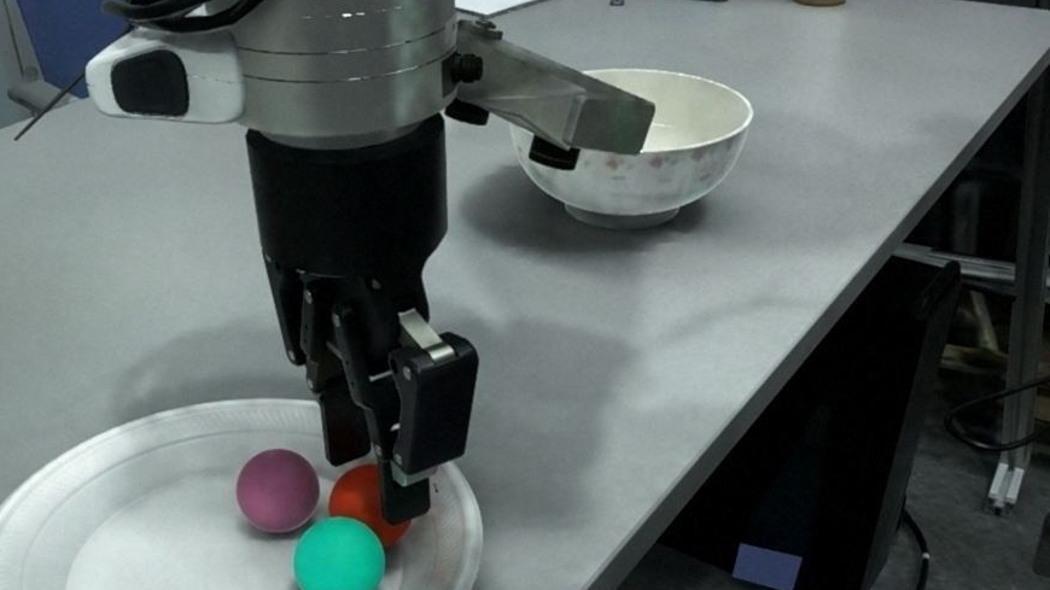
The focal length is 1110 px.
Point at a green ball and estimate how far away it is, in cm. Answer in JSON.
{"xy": [346, 571], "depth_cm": 46.8}
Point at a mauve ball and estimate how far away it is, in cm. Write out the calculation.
Position in the image: (268, 483)
Endpoints: (235, 490), (319, 490)
Size in the image = 319 - 235 = 84 px
Physical size ≈ 3.9 cm
Depth = focal length × physical size / size in the image = 1110 × 3.9 / 84 = 51.5 cm
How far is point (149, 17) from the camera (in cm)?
36.0
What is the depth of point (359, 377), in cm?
44.5
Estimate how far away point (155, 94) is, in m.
0.39
